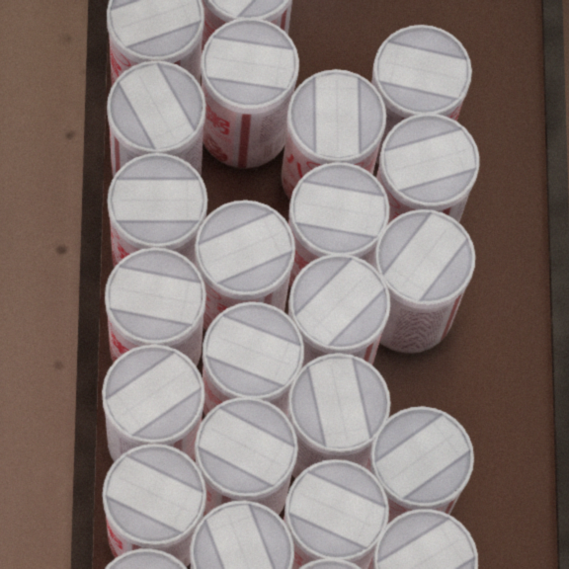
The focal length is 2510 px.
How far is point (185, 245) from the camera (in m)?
1.662
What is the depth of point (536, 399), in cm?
174.2
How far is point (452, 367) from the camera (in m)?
1.748
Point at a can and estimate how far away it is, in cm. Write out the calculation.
Location: (157, 280)
Edge pixels: (105, 303), (205, 308)
Size in the image = sqrt((205 - 105)**2 + (308 - 303)**2) = 100 px
True size ~ 6.5 cm
Distance = focal length * true size / size in the image = 2510 * 6.5 / 100 = 163.2 cm
